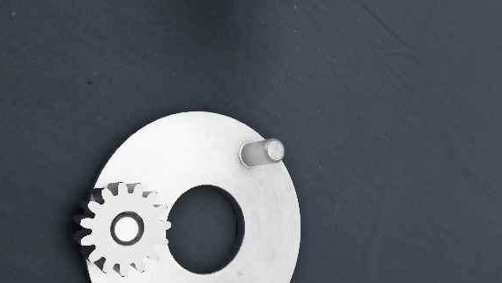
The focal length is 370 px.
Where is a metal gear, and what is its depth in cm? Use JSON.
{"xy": [119, 198], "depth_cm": 16.4}
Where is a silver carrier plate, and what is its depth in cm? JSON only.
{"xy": [199, 141], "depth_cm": 21.3}
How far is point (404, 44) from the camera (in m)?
0.31
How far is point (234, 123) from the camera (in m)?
0.22
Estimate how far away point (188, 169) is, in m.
0.21
